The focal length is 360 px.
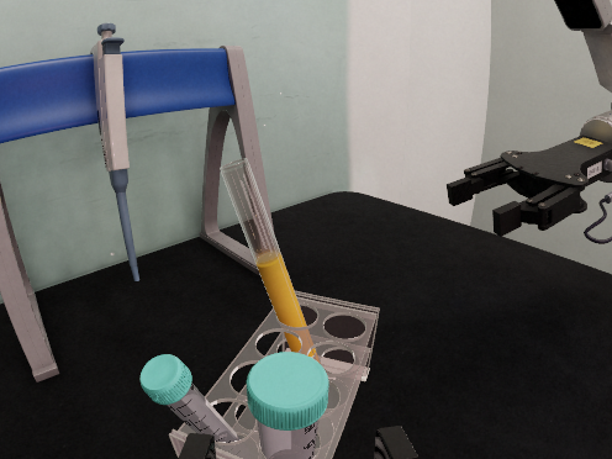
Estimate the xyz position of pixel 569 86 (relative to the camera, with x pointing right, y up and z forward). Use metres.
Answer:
(1.048, 0.544, 1.101)

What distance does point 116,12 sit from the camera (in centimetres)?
34.5

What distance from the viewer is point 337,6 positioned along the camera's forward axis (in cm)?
60.3

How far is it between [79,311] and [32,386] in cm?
12.0

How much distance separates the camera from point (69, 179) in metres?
0.374

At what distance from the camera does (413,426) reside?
243 millimetres

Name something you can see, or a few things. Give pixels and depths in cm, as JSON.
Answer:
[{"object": "test tube", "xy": [239, 177], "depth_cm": 21.4}]

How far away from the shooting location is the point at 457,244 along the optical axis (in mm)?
531

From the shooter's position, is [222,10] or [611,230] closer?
[222,10]

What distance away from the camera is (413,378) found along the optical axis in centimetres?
29.0

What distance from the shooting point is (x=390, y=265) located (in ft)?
1.547

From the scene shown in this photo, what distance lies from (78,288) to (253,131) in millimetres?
291

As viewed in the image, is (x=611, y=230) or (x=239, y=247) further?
(x=611, y=230)

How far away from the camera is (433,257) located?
49.4 centimetres

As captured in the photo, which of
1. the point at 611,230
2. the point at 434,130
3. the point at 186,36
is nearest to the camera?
the point at 186,36

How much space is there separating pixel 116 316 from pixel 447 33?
112.2 cm

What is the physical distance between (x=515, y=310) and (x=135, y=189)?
500 mm

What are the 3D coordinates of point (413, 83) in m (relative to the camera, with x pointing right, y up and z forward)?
(0.288, 0.380, 0.877)
